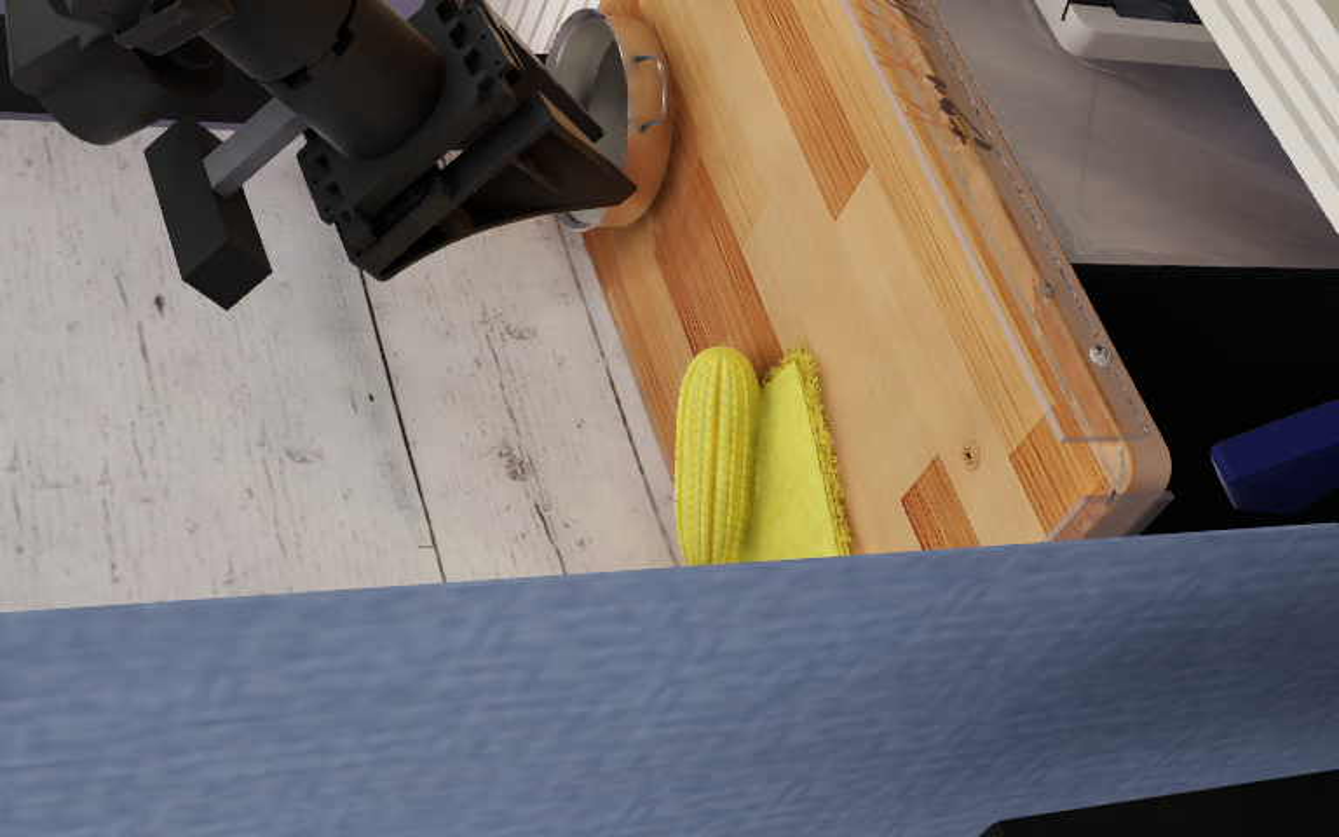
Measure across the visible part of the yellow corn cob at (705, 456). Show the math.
Real size ≈ 3.3 cm
Endpoints: (675, 456), (756, 456)
Size in pixels = 756 - 675 = 81 px
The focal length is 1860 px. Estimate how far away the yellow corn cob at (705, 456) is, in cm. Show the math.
Distance = focal length · real size / size in pixels = 1860 · 3.3 / 81 = 75.8 cm
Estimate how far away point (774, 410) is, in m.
0.738
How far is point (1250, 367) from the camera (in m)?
0.693
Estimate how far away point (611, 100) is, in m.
0.880
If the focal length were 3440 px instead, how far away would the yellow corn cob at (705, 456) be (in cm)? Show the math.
Distance = focal length · real size / size in pixels = 3440 · 3.3 / 81 = 140.1 cm
